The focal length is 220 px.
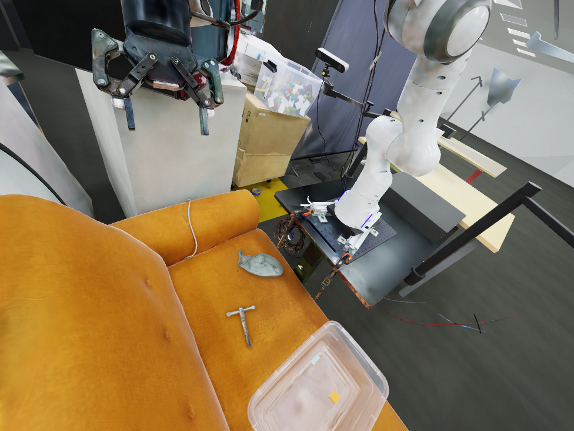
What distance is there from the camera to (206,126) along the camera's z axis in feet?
1.067

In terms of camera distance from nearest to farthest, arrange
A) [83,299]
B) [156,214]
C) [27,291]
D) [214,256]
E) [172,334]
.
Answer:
1. [27,291]
2. [83,299]
3. [172,334]
4. [156,214]
5. [214,256]

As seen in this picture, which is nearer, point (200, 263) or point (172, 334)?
point (172, 334)

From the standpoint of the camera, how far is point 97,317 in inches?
17.24

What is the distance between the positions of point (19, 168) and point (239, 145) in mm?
1131

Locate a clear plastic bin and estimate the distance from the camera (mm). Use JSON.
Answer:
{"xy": [279, 417], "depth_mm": 676}

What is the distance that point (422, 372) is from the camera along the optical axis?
1364 mm

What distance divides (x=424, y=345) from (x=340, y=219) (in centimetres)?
132.3

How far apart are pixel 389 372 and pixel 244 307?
1068mm

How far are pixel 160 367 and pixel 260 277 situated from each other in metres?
0.534

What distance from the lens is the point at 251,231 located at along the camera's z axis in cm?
120.4

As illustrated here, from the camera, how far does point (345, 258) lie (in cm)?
78.5

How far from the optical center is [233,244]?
1.084 meters

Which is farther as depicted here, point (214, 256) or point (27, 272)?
point (214, 256)

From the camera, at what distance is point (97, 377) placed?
375mm

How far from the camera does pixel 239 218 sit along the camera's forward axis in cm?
109.0

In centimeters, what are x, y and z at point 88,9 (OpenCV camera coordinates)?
(-41.9, -43.5, 45.9)

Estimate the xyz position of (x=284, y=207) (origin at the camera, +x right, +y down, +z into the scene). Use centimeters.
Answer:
(-1.2, -3.5, 94.5)
